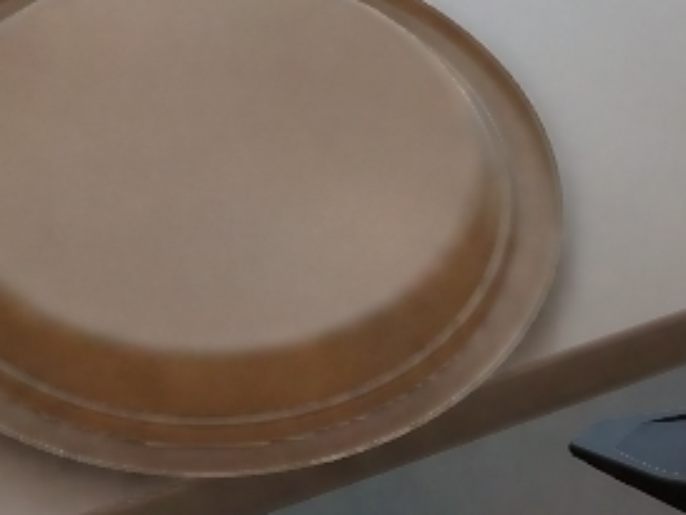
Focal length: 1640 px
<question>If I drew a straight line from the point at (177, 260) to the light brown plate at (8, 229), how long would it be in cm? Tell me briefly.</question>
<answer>About 5.1 cm apart.</answer>
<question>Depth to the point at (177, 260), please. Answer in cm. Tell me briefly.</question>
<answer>Depth: 47.8 cm.</answer>
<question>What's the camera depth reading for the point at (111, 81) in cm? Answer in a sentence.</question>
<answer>The point at (111, 81) sits about 52.3 cm away.</answer>
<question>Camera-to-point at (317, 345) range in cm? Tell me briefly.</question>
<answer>Maybe 46.4 cm.</answer>
